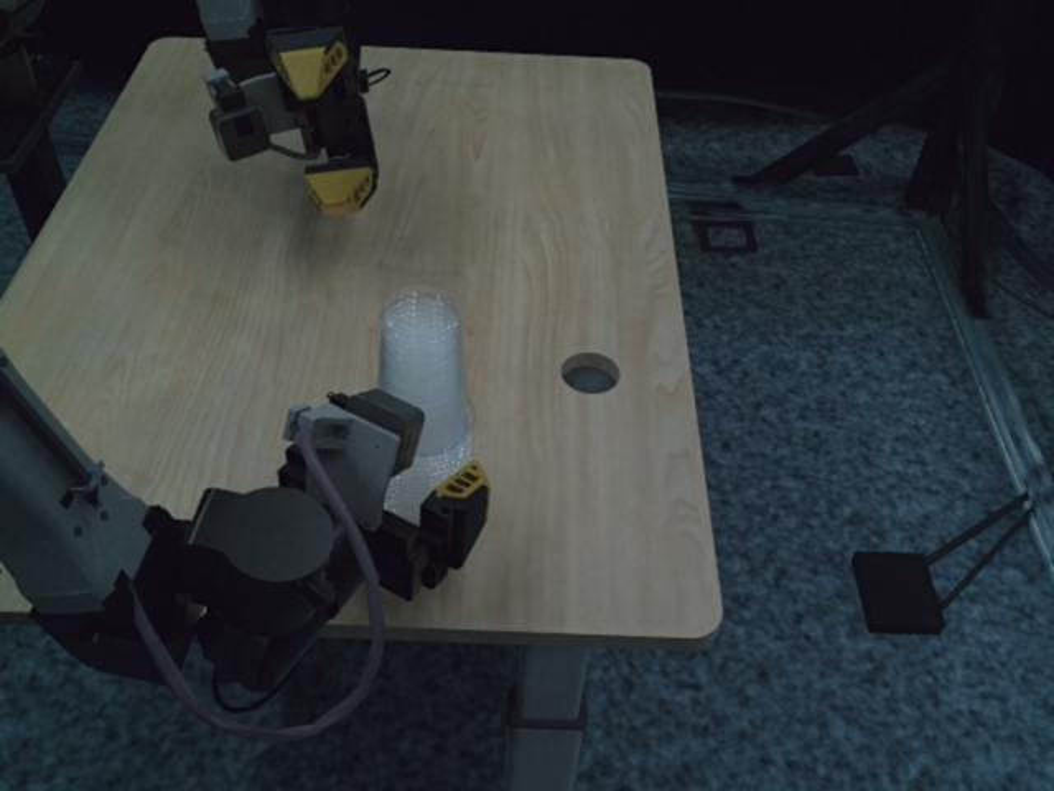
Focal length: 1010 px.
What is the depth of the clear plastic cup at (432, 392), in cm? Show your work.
Actual size ≈ 10.9 cm
Endpoints: (419, 285), (440, 452)
Size in the image = sqrt((440 - 419)^2 + (452 - 285)^2) = 168 px
Depth = focal length * actual size / size in the image = 1010 * 10.9 / 168 = 65.5 cm
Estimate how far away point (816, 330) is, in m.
1.806
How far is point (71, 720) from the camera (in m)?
1.245
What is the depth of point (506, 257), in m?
0.950
